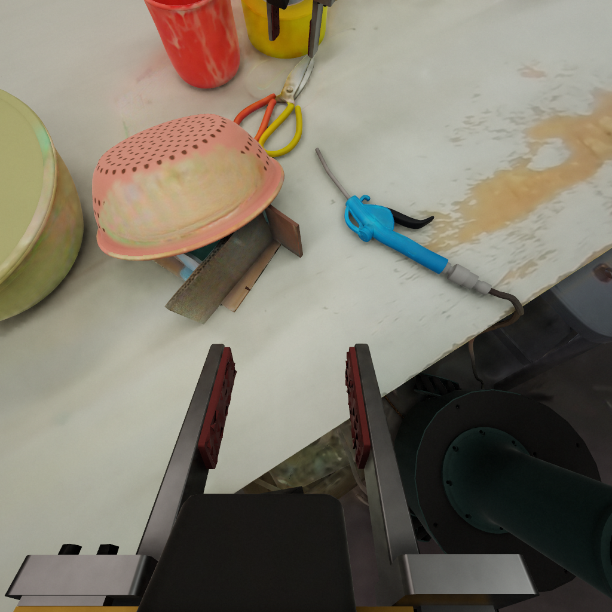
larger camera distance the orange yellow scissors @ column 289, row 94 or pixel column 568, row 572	pixel column 568, row 572
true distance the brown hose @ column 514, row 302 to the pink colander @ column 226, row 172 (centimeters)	36
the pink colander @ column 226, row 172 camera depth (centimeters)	30
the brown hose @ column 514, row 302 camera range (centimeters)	37
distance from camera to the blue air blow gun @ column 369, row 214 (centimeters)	41
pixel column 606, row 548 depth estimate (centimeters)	42
